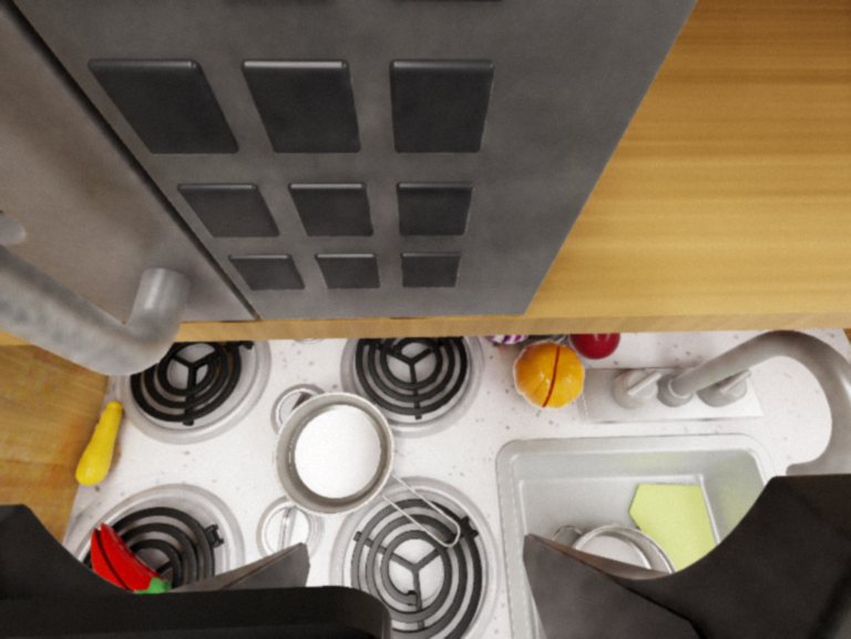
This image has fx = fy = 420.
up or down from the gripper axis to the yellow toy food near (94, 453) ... Down.
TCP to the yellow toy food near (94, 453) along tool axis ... 19 cm.
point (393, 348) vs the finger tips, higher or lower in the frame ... Higher.
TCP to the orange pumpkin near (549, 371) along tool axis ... 21 cm.
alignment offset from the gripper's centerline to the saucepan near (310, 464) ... Left: 9 cm, down: 13 cm.
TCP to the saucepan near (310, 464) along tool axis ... 19 cm.
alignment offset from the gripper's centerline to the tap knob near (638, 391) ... Right: 19 cm, down: 7 cm.
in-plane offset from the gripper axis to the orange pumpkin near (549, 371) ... Right: 12 cm, down: 5 cm.
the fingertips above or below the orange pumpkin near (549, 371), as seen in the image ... Below.
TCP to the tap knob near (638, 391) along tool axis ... 20 cm.
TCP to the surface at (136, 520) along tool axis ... 16 cm.
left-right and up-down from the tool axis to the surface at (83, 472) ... Left: 27 cm, down: 12 cm.
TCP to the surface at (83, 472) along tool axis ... 18 cm.
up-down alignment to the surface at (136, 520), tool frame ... Down: 15 cm.
